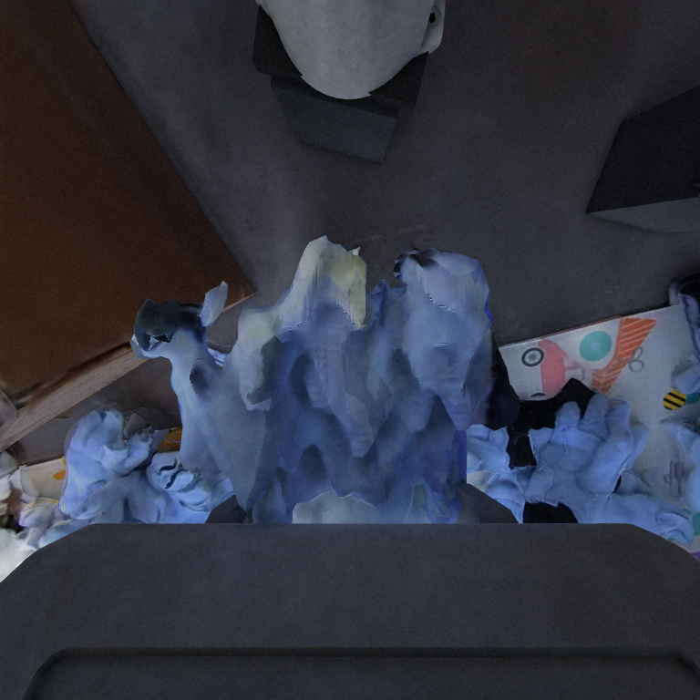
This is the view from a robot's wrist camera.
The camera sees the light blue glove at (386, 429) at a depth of 0.129 m.
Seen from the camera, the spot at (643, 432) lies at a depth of 0.622 m.
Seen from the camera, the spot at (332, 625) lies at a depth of 0.082 m.
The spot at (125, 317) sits 0.276 m from the camera.
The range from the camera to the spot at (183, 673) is 0.075 m.
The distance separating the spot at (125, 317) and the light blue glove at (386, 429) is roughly 0.252 m.
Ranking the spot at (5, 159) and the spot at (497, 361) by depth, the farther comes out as the spot at (5, 159).
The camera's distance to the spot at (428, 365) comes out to 0.119 m.
